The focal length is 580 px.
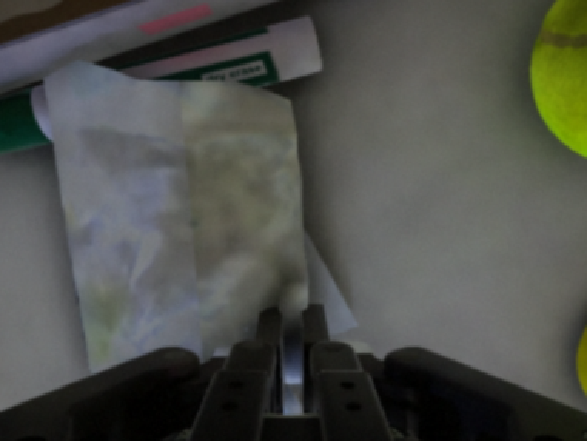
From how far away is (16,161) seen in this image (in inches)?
8.25

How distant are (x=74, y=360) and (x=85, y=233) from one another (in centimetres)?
6.2

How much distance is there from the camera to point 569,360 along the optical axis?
22.3 centimetres

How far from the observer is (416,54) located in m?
0.205

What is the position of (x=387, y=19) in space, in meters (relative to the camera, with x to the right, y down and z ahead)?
(0.033, -0.069, 0.204)

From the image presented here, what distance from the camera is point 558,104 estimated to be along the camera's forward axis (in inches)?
6.73

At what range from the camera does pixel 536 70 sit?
0.583 ft

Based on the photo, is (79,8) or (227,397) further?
(79,8)

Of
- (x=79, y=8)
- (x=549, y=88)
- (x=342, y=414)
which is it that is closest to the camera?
(x=342, y=414)

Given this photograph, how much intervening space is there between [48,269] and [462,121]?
16.1 centimetres

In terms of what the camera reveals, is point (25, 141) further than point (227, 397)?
Yes

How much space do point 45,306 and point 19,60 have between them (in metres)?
0.092

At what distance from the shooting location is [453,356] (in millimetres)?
222

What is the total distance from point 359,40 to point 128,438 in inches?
5.78

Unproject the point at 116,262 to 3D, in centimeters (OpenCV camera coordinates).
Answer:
(-5.6, 1.4, 18.4)

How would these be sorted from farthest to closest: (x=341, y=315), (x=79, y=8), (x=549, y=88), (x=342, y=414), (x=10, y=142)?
(x=341, y=315)
(x=10, y=142)
(x=549, y=88)
(x=79, y=8)
(x=342, y=414)

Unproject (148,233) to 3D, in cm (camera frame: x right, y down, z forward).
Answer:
(-4.3, 0.4, 17.5)

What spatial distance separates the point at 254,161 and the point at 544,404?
4.14 inches

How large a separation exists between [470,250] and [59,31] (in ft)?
0.505

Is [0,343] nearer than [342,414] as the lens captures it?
No

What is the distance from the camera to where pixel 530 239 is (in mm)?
216

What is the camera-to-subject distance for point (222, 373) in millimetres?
123

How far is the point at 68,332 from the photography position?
21.9 centimetres
